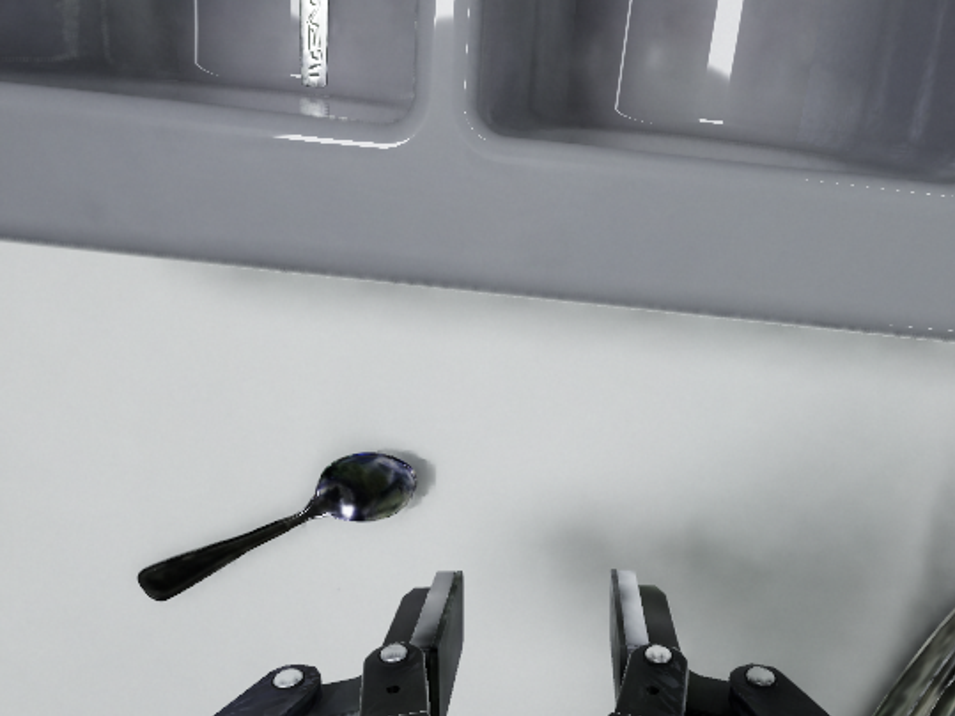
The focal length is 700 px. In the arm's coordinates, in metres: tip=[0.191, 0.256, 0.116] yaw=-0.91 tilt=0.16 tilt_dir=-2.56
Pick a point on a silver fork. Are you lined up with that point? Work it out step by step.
Silver fork: pixel (934, 693)
Spot straight below the gripper: (551, 441)
Error right in the picture ≈ 0.163 m
Error up in the picture ≈ -0.109 m
Picture right, in the arm's axes = (cos(yaw), sin(yaw)) = (cos(-0.91), sin(-0.91)) = (0.614, -0.790)
Picture up, in the arm's axes = (-sin(yaw), cos(yaw)) = (0.790, 0.614)
Move = error right × picture right + error up × picture up = 0.163 × (0.614, -0.790) + (-0.109) × (0.790, 0.614) = (0.014, -0.196) m
Target = tip + move = (0.191, 0.256) + (0.014, -0.196) = (0.205, 0.060) m
Distance to move = √(0.014² + (-0.196)²) = 0.196 m
Lined up (within 0.02 m)? 0.196 ≥ 0.02, so no
